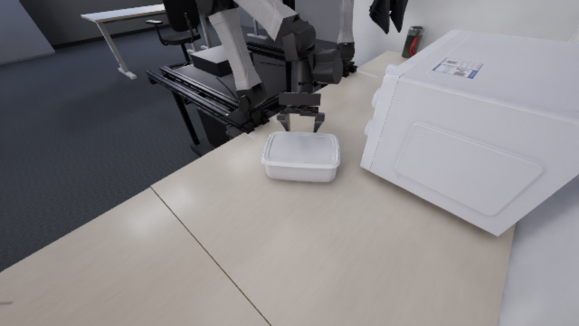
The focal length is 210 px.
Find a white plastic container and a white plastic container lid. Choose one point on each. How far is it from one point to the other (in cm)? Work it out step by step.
White plastic container: pixel (318, 174), depth ≈ 51.5 cm
White plastic container lid: pixel (296, 155), depth ≈ 52.1 cm
Difference across the image ≈ 7.2 cm
Depth difference = 52.1 − 51.5 = 0.6 cm
Distance = √(difference across the image² + depth difference²) = √(7.2² + 0.6²) = 7.2 cm
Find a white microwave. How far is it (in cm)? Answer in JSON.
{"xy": [481, 130], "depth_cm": 33.3}
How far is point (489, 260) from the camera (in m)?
0.39
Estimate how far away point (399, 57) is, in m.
1.21
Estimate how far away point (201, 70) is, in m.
1.16
